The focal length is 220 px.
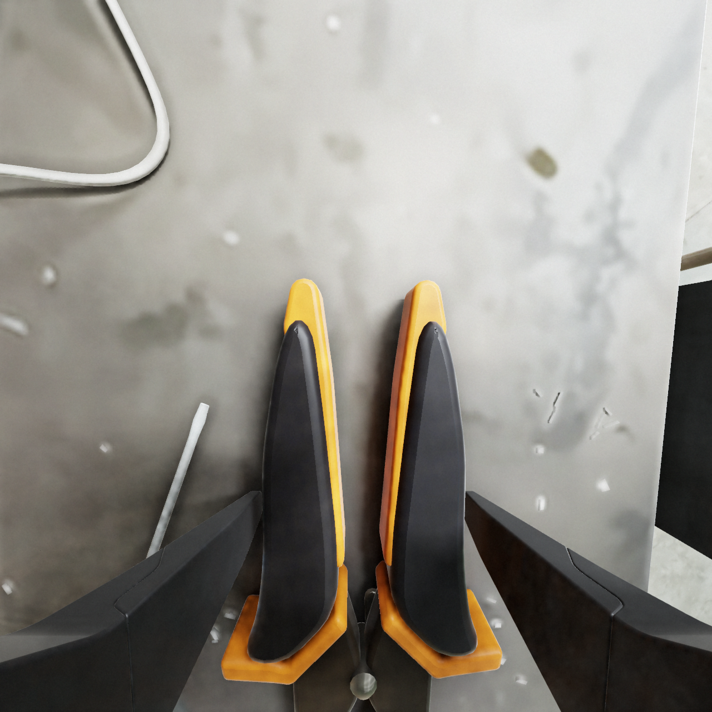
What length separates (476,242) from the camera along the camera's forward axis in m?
0.094

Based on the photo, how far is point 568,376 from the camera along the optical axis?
98 millimetres

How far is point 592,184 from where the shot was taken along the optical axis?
0.095m

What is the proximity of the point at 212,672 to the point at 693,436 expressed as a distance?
0.264m

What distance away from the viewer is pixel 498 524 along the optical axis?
71 millimetres

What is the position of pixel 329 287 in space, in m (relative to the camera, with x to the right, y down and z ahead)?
(-0.011, -0.029, 0.093)

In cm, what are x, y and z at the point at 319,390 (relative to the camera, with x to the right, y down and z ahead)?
(-1.2, 1.2, 7.5)

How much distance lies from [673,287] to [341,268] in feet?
0.482

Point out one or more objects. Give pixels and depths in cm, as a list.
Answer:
- white cable [77, 179]: 8.3 cm

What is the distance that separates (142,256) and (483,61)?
161 millimetres

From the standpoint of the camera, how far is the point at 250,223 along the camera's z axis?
91mm

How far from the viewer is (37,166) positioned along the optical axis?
0.087 metres

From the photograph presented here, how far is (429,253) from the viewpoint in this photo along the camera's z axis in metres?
0.094

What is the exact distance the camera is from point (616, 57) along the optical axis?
3.63 inches

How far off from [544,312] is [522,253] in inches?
1.09
